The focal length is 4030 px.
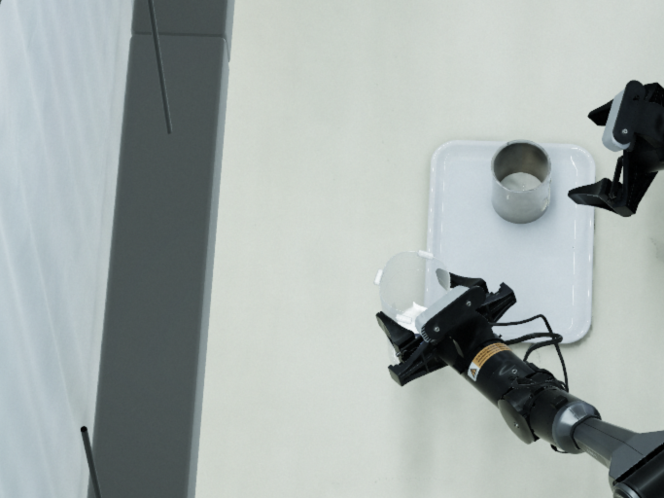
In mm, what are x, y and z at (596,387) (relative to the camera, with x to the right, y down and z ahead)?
(304, 159, 4638)

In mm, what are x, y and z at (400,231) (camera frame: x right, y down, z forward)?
(80, -20, 4739)

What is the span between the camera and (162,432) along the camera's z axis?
2.651 m

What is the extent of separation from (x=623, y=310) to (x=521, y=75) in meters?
0.335

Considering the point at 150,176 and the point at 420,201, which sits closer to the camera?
the point at 150,176

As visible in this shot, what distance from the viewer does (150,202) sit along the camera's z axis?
2729 mm

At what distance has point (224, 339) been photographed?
468.3 cm

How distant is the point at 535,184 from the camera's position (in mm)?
4748

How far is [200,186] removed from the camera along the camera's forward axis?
2734mm

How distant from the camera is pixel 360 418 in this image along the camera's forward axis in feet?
15.193

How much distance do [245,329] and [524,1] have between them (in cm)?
54.8

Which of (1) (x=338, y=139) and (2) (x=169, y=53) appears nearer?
(2) (x=169, y=53)

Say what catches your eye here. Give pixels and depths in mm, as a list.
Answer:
- silver metal cup [517,200]: 4683 mm

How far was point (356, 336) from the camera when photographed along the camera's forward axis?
4.679 metres

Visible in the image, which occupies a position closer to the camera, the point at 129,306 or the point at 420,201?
the point at 129,306

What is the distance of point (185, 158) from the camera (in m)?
2.744

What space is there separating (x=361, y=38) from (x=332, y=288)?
33.8cm

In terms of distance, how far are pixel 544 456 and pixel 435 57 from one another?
53.9cm
